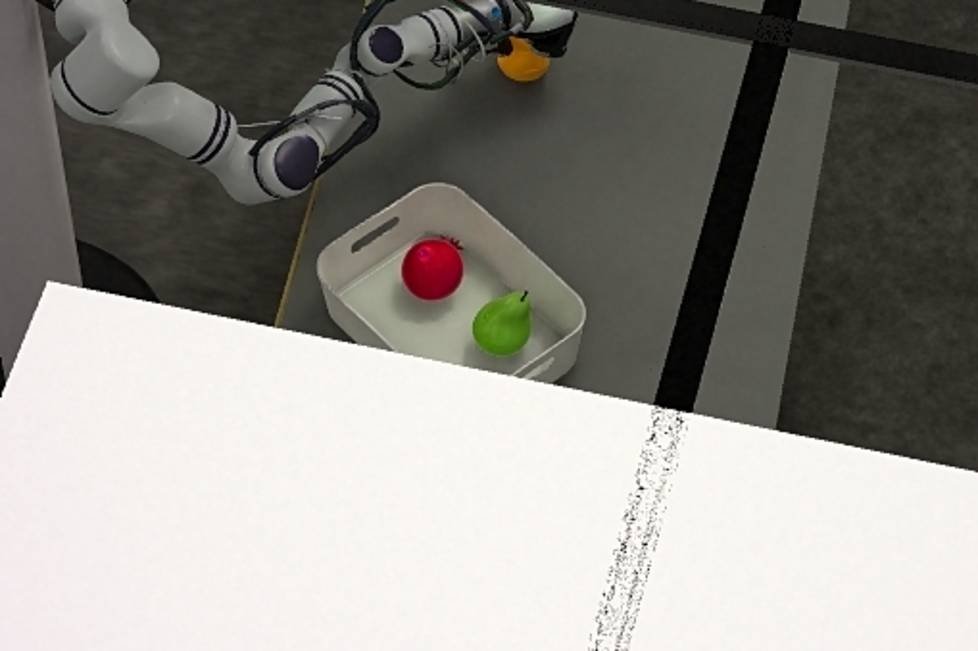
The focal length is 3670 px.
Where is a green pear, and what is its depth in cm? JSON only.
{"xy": [510, 327], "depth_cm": 436.0}
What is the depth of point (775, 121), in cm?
463.7
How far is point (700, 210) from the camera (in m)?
4.551
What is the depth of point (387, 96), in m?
4.646
